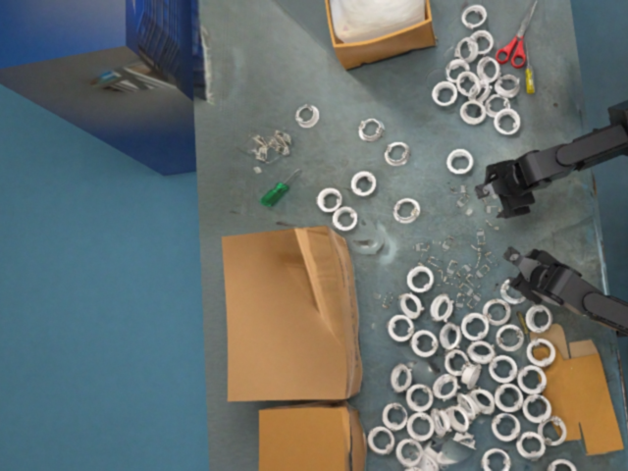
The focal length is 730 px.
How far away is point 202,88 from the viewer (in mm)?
1983

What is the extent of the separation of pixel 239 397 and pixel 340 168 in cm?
62.1

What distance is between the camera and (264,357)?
1.60m

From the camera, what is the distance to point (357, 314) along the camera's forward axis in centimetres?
171.8

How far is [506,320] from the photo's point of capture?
167.4cm

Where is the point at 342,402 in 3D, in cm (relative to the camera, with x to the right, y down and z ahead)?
(6.4, 37.0, 161.7)

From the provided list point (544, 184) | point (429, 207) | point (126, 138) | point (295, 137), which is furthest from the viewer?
point (126, 138)

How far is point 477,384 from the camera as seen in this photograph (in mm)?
1669

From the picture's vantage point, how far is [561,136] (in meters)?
1.72

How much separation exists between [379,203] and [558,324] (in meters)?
0.51

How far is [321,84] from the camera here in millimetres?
1897

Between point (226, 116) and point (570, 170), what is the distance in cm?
91.0

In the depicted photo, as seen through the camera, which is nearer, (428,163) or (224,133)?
(428,163)

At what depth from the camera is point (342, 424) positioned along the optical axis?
1543mm

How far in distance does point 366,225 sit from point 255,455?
2.035ft

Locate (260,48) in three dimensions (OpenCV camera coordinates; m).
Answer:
(-0.143, -0.499, 1.960)

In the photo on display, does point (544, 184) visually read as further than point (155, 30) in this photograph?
No
